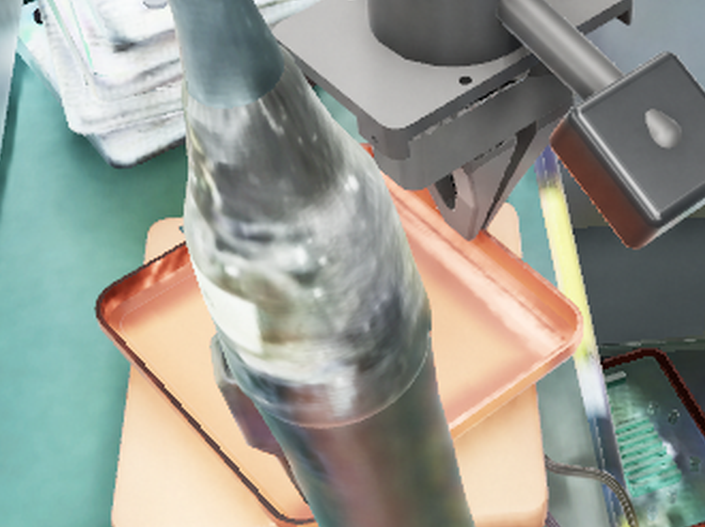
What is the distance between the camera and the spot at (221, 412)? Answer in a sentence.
Its depth is about 0.519 m.
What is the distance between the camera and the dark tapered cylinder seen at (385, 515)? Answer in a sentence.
Its depth is about 0.315 m.
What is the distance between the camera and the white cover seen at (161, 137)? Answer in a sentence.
Its depth is about 0.643 m.
